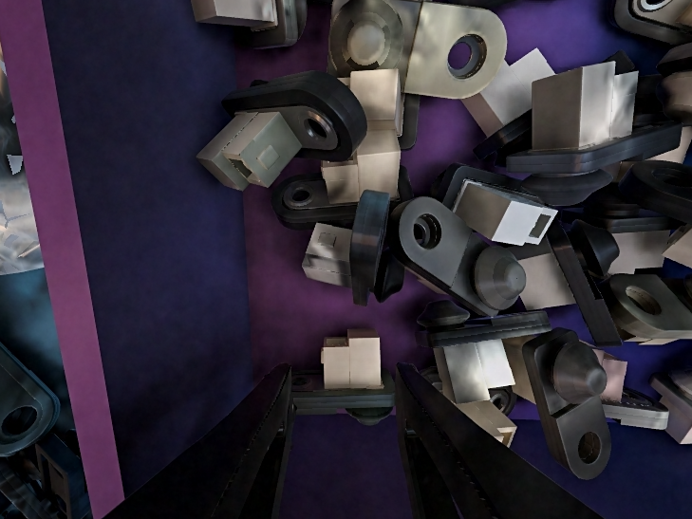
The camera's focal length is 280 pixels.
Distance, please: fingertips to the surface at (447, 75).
The surface at (447, 75) is 9.2 cm away.
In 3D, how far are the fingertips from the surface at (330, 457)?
Distance is 4.5 cm.
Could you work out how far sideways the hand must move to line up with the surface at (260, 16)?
That's 2.3 cm left.
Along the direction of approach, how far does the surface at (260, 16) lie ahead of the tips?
The surface at (260, 16): 2.0 cm.
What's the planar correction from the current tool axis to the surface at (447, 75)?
You'd move 2.8 cm right and 8.6 cm up.
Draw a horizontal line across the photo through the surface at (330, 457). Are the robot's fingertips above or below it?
The robot's fingertips appear above the surface at (330, 457) in the photo.
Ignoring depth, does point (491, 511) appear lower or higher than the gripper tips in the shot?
In the shot, point (491, 511) appears lower than the gripper tips.
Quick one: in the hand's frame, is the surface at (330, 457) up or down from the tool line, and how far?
The gripper should go 4.3 cm down.
